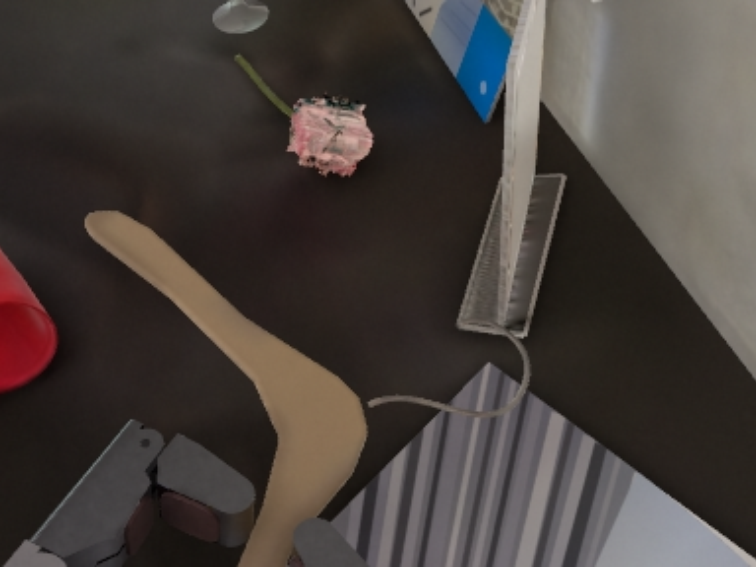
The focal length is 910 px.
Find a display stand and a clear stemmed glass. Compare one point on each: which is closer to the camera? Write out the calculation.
Display stand: pixel (493, 296), depth ≈ 63.0 cm
Clear stemmed glass: pixel (241, 22), depth ≈ 85.7 cm
Compare the depths: 63.0 < 85.7
Closer to the camera: display stand
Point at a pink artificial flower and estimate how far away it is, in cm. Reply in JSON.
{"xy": [329, 140], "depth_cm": 68.6}
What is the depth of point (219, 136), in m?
0.763
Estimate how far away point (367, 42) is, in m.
0.836
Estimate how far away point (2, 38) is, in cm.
87.4
